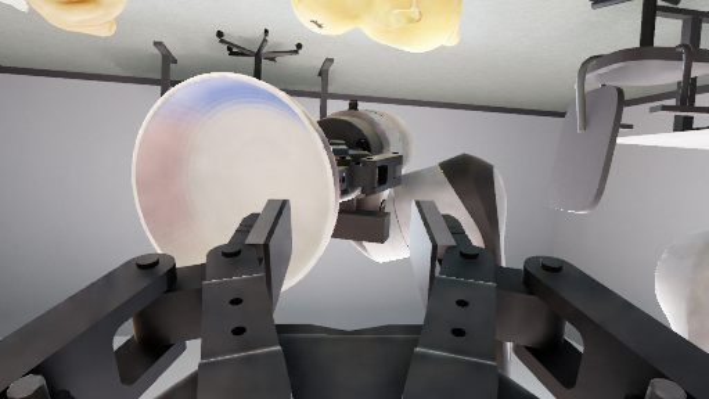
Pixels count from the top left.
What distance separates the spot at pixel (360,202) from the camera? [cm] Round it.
46 centimetres.
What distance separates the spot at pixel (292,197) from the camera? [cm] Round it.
28 centimetres.
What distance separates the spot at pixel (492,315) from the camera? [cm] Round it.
8 centimetres.
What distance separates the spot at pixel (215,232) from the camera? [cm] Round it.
29 centimetres.
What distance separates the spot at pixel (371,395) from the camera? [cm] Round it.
7 centimetres.
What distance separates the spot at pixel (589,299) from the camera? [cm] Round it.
9 centimetres.
